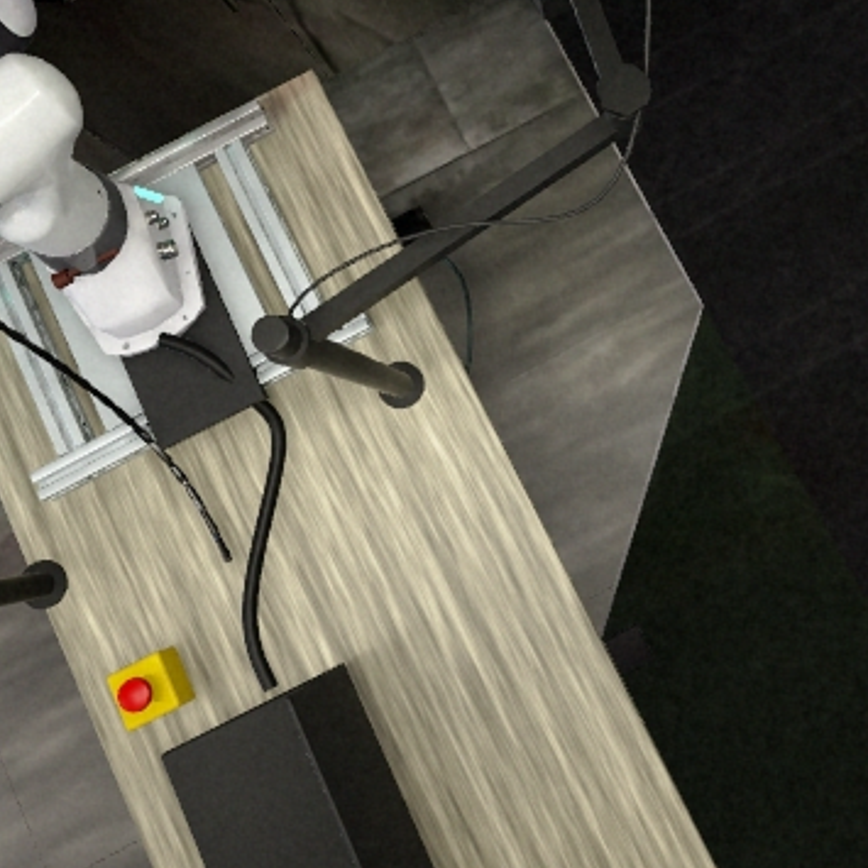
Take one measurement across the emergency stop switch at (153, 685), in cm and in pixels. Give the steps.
True size ~ 8.8 cm
Edges: (117, 704), (185, 670)
Size in pixels = sqrt((185 - 117)**2 + (704 - 670)**2) = 76 px
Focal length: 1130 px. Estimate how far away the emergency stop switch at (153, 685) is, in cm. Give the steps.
Distance = focal length * true size / size in pixels = 1130 * 8.8 / 76 = 130.8 cm
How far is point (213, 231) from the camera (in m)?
1.436
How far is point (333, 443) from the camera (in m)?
1.418
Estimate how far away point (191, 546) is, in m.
1.410
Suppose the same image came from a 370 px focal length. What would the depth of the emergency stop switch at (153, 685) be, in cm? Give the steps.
Distance = focal length * true size / size in pixels = 370 * 8.8 / 76 = 42.8 cm
